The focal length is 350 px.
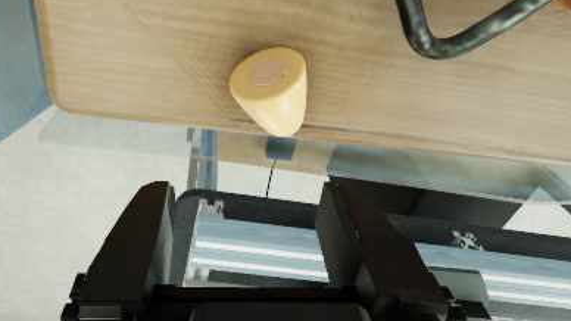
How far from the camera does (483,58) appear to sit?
0.660 ft

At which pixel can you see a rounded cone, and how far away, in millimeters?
[274,80], 157 millimeters

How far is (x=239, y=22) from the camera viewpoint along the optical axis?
16.5cm

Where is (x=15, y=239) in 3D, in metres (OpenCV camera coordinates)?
(-0.980, 0.287, 1.123)

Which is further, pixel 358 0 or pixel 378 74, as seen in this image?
pixel 378 74

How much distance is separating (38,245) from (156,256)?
140.8 cm

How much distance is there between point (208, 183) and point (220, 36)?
197 mm

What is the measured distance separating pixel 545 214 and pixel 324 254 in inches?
60.58

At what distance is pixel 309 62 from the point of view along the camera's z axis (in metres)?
0.185

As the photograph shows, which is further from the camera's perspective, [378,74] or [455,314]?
[378,74]

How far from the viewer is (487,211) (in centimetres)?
58.8

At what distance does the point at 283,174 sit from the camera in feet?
3.665

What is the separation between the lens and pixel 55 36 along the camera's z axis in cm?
15.2

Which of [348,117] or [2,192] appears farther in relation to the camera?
[2,192]

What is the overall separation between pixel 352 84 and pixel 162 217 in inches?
5.29

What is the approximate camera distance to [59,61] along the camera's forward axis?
0.159 meters

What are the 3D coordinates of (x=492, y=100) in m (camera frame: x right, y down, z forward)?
(0.111, -0.035, 0.219)

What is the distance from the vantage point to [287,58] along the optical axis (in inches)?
6.51
